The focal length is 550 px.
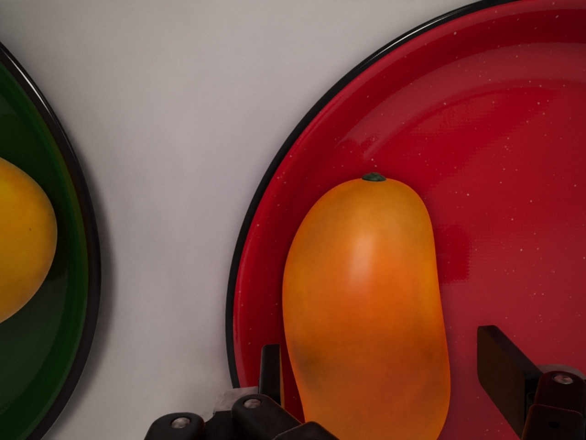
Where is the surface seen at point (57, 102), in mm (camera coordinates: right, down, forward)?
(-93, -46, 218)

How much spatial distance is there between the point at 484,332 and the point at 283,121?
110mm

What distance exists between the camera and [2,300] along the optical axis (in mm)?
177

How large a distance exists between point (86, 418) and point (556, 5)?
0.253 meters

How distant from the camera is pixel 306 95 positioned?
0.722 feet

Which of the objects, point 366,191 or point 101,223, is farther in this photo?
point 101,223

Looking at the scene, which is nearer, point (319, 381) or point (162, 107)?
point (319, 381)

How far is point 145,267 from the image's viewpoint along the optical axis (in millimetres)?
233

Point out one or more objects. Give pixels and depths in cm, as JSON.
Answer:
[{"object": "yellow orange mango", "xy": [361, 376], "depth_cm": 18.7}]

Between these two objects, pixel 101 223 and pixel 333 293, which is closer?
pixel 333 293

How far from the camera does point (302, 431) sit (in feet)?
0.414

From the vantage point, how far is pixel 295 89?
219 mm

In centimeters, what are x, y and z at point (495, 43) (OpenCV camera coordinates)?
(7.6, -6.6, 20.7)

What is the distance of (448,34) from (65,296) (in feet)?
0.591

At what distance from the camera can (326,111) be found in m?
0.195

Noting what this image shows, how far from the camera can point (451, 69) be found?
0.696ft

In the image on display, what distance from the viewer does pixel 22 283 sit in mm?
183

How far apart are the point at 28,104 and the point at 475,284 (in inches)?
7.34
